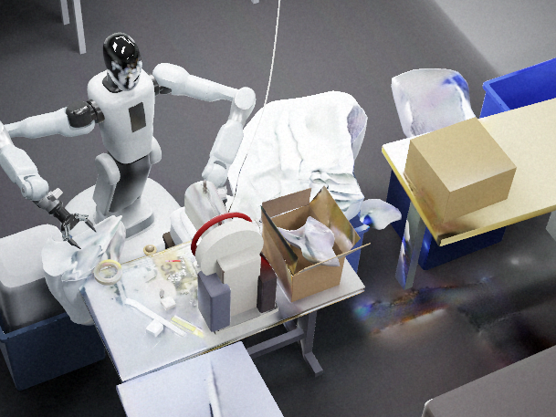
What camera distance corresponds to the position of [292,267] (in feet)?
14.440

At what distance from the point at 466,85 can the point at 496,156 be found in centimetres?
88.3

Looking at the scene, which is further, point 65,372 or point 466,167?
point 65,372

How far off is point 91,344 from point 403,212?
1661mm

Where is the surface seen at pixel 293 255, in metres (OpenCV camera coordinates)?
(0.060, 0.183, 4.370)

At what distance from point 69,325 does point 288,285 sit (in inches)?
40.66

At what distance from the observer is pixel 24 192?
14.339 ft

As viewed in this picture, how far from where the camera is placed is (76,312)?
475.0 cm

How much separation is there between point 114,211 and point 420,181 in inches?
56.94

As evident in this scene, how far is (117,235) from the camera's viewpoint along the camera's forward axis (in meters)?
4.711

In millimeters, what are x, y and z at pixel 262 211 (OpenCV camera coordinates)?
(-62, 11, 4513)

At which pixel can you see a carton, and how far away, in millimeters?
[453, 165], 4804 millimeters

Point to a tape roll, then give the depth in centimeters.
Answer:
(110, 264), 464.1 centimeters

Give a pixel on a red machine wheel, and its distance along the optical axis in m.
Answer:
(212, 223), 4.231 m

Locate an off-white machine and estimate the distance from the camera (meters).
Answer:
(230, 275), 4.266 meters

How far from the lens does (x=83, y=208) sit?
5446 millimetres

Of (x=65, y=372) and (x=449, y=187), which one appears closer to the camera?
(x=449, y=187)

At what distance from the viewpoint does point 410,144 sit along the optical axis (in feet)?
16.091

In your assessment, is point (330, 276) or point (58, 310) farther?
point (58, 310)

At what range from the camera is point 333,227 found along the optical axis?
455.5 centimetres

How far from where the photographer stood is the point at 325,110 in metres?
5.381
